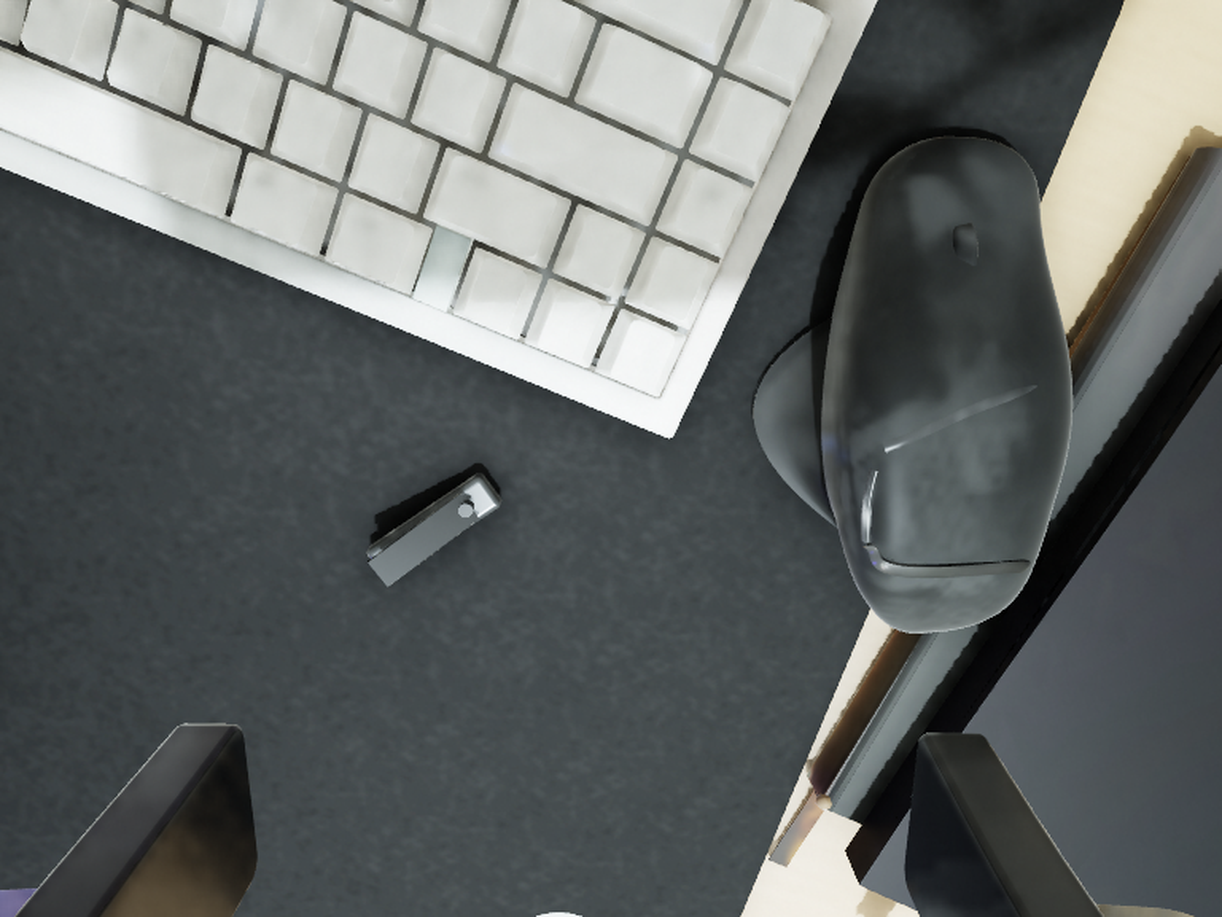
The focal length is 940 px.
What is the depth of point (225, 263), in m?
0.251
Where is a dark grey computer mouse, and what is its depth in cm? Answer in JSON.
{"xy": [931, 457], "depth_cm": 22.1}
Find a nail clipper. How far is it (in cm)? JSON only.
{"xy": [406, 540], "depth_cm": 25.8}
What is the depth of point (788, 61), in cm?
20.3
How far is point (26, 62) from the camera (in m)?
0.212
